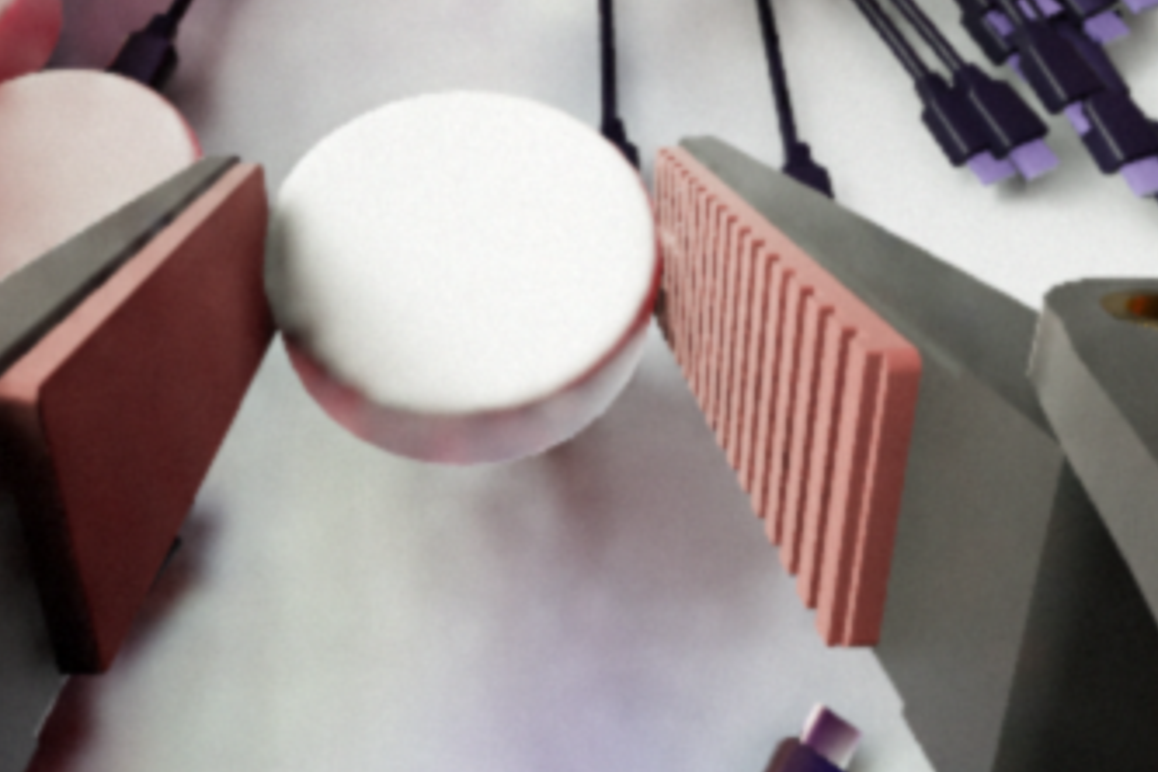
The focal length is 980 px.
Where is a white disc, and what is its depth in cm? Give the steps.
Position in the image: (474, 241)
Edge pixels: (265, 278), (660, 278)
Size in pixels = 660 - 265 = 395 px
Real size ~ 4.7 cm
Distance from the camera = focal length * real size / size in pixels = 980 * 4.7 / 395 = 11.7 cm
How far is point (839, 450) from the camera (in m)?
0.061
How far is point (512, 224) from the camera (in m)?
0.119
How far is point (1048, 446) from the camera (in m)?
0.044
